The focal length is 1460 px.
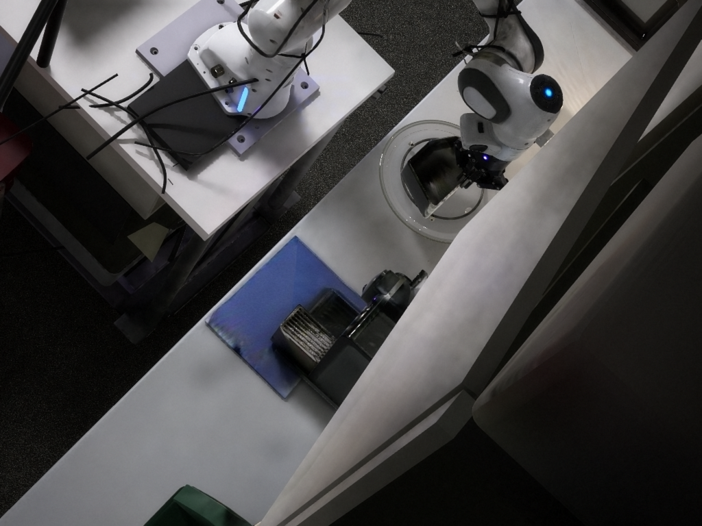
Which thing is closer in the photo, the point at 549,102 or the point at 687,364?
the point at 687,364

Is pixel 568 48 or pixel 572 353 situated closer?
pixel 572 353

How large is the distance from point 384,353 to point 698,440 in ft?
2.925

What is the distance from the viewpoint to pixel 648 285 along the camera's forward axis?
1035 mm

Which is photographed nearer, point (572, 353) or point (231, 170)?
point (572, 353)

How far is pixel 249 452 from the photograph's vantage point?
2.546 meters

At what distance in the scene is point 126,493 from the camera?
244.8 cm

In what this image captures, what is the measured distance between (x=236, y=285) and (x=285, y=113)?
1.587 ft

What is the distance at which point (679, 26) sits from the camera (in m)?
1.470

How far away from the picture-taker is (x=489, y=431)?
1156 mm

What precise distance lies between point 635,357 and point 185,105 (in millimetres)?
1998

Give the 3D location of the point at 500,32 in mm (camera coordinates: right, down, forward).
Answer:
(261, -402, 2537)

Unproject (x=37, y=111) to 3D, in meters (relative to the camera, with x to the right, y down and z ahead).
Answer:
(-0.674, -0.325, 3.133)

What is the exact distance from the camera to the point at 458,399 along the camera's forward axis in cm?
117.8

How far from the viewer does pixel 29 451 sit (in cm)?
332.8

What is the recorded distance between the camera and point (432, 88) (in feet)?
13.360

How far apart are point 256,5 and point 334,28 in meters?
0.527
